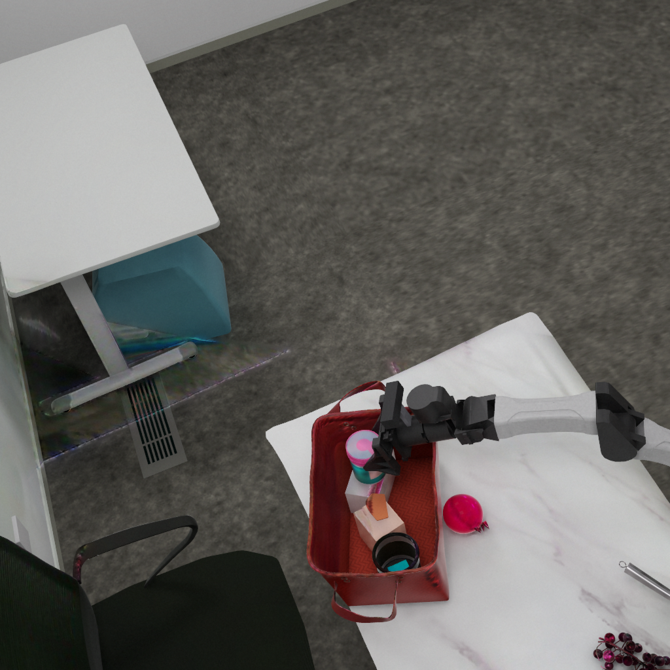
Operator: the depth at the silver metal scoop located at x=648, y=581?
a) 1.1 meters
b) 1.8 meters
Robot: b
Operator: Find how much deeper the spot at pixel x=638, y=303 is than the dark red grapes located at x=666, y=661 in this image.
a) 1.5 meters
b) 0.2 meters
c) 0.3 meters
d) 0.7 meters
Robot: a
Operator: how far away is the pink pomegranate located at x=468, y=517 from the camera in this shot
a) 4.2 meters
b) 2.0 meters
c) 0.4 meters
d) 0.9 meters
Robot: b
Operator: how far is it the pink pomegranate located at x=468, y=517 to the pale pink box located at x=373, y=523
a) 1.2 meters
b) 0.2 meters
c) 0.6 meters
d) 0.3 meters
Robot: b
